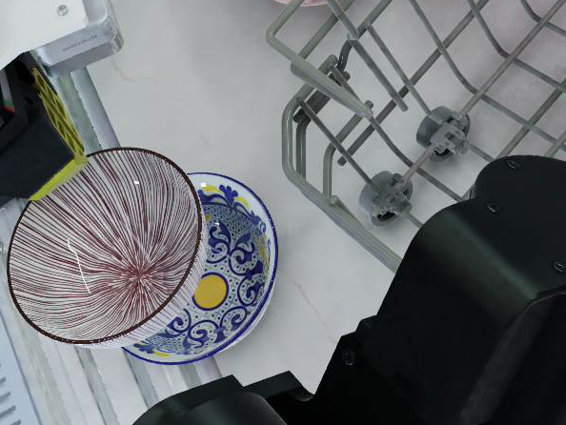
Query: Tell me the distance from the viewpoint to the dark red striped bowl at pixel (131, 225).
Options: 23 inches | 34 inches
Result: 34 inches
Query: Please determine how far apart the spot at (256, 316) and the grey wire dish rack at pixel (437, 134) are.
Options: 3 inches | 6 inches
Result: 6 inches
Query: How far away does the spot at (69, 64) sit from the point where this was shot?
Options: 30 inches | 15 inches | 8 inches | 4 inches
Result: 30 inches
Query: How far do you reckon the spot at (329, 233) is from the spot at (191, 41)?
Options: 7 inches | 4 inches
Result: 7 inches
